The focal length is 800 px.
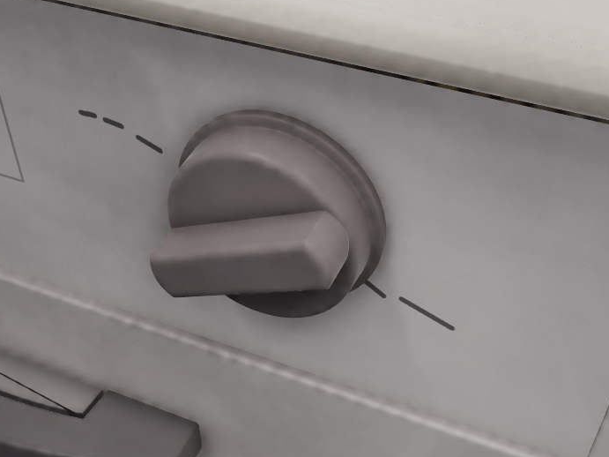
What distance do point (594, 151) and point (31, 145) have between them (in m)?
0.12

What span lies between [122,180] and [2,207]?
0.04m

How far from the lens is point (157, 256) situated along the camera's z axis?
15.1 cm

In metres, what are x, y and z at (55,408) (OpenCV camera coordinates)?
(-0.069, 0.050, 0.221)

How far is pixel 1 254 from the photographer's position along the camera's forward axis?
21.0 centimetres

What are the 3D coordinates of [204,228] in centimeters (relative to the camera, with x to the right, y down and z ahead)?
(-1.9, 0.0, 15.2)

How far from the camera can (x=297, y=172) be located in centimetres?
13.8

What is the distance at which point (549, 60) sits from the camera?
0.11m

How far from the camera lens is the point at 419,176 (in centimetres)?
14.1

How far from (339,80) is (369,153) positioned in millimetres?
14

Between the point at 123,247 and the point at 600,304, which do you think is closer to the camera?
the point at 600,304

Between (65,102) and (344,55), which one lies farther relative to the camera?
(65,102)

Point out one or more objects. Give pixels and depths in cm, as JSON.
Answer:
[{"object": "oven knob", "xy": [230, 209], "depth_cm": 14.8}]

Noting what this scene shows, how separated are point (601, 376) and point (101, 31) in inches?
4.51

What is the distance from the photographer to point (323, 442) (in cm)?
19.7

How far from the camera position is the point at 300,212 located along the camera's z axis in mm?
142

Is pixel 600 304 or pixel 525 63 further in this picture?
pixel 600 304

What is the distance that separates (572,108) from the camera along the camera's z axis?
11.3 centimetres
